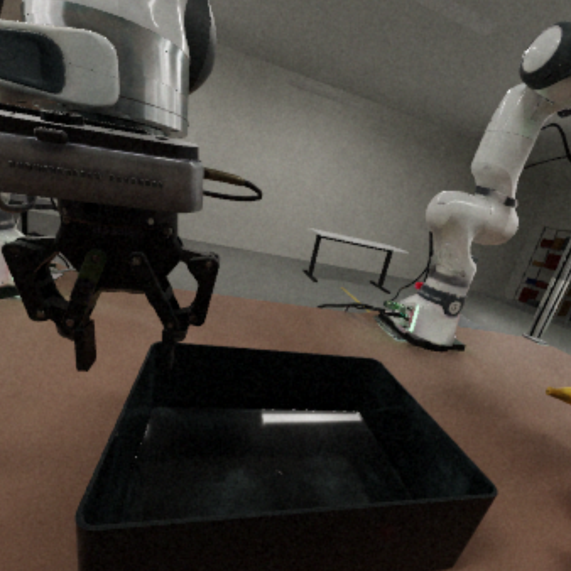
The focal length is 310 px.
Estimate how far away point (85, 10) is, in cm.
15.7
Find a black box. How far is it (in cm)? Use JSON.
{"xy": [179, 527], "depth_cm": 19.0}
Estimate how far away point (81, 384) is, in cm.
42.7
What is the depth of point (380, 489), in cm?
36.5
